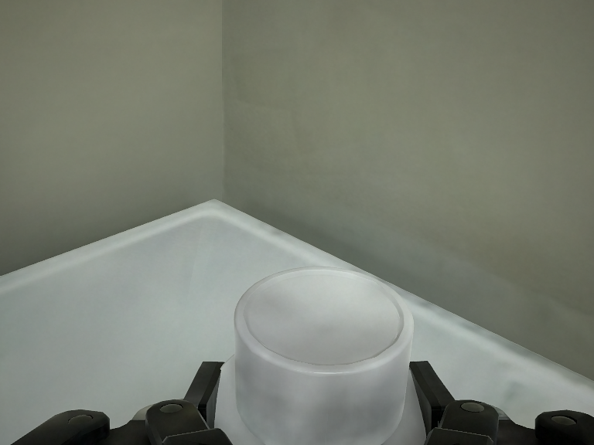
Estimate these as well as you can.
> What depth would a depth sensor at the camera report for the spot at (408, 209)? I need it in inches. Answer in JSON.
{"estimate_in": 31.9}
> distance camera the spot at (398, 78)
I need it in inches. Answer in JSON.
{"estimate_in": 29.8}
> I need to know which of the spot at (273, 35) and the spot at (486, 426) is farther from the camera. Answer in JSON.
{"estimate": "spot at (273, 35)"}
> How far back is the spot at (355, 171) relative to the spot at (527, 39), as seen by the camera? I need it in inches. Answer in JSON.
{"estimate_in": 8.8}
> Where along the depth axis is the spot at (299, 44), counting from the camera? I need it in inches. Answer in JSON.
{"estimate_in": 33.6}
